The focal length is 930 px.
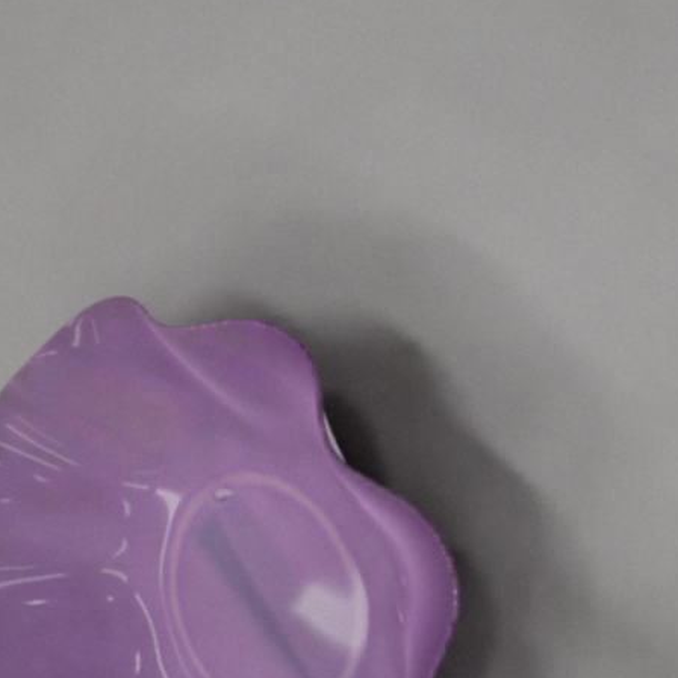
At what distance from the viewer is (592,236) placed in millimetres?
267

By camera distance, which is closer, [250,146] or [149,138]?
[250,146]

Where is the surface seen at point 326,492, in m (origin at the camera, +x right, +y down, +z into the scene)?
(-0.004, 0.053, 0.316)

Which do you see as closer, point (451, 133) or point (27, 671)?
point (451, 133)

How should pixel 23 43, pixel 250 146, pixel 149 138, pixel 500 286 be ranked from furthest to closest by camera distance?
1. pixel 23 43
2. pixel 149 138
3. pixel 250 146
4. pixel 500 286

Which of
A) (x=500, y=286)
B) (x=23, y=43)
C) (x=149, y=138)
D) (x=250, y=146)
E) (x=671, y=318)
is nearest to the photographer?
(x=671, y=318)

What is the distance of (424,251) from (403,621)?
11.7 cm

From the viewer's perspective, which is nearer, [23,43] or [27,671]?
[27,671]

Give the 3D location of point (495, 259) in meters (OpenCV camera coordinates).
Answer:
(0.047, -0.024, 0.284)

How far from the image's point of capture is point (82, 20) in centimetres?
39.2

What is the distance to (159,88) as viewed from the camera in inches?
14.42

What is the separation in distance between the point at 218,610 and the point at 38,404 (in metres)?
0.103

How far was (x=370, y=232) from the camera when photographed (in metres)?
0.310

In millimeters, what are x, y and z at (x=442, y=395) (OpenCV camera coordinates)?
(33, 18, 295)

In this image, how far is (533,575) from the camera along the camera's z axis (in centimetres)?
27.7

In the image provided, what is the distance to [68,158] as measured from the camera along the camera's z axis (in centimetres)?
39.9

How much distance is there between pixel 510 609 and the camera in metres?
0.281

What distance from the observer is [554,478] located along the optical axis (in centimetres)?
27.3

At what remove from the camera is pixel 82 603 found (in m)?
0.364

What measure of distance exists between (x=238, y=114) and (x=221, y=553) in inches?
6.39

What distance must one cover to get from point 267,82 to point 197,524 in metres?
0.165

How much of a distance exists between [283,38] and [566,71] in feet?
0.348

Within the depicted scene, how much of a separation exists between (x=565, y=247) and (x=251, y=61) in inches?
5.43
